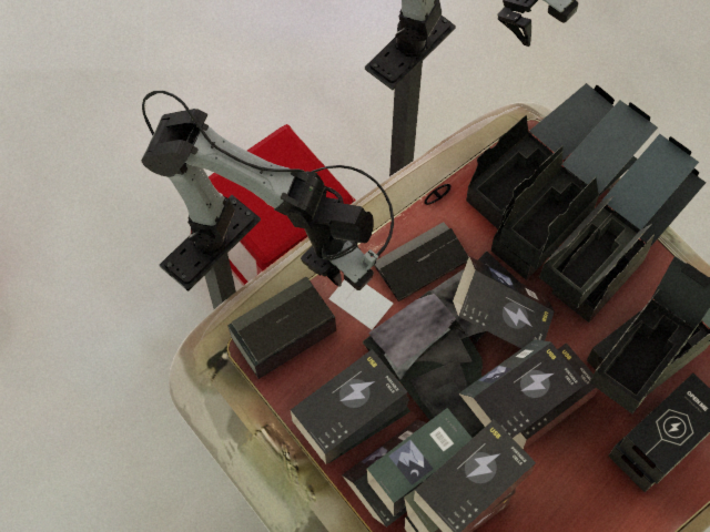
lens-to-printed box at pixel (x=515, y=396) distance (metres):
2.24
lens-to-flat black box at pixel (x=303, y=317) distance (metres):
2.37
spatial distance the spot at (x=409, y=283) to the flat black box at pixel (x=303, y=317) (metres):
0.24
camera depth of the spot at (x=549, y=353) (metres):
2.27
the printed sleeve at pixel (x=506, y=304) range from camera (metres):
2.36
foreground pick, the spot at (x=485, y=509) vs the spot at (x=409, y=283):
spot at (x=485, y=509)
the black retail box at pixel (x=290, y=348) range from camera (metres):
2.38
